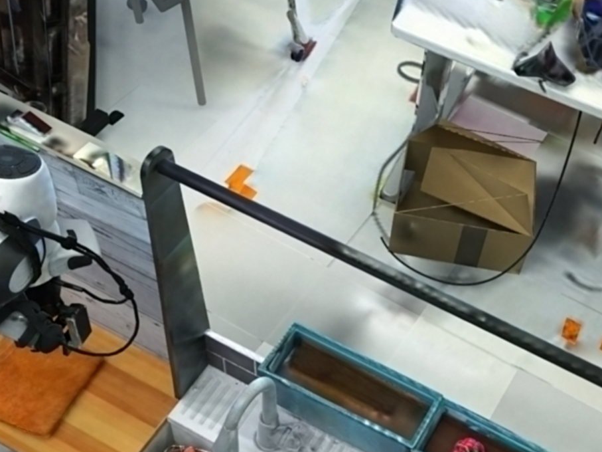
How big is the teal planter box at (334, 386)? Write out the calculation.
True size ≈ 26.1 cm
Endpoints: (270, 352), (422, 433)
Size in pixels = √((422 − 270)² + (433 − 352)²) = 172 px
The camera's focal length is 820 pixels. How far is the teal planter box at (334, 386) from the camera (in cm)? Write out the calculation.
Distance = focal length × true size / size in pixels = 820 × 26.1 / 172 = 124.4 cm
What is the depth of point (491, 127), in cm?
273.4
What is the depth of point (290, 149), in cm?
256.7
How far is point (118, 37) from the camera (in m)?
2.799
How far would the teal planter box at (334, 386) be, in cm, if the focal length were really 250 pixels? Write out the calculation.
Distance = focal length × true size / size in pixels = 250 × 26.1 / 172 = 37.9 cm
